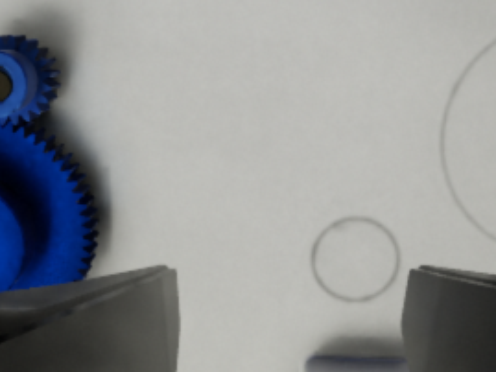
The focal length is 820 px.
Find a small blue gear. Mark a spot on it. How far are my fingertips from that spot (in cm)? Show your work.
Where the fingertips would meet: pixel (291, 293), depth ≈ 11.3 cm
Small blue gear: pixel (32, 87), depth ≈ 19.6 cm
Ahead = object depth − fingertip depth = 19.6 − 11.3 = 8.3 cm
Right of the fingertips ≈ -5.7 cm
Down from the fingertips ≈ -3.5 cm
Distance = √(ahead² + right² + down²) = √(8.3² + (-5.7)² + (-3.5)²) = 10.7 cm
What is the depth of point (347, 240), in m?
0.218
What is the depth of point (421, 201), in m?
0.215
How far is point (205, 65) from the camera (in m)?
0.210
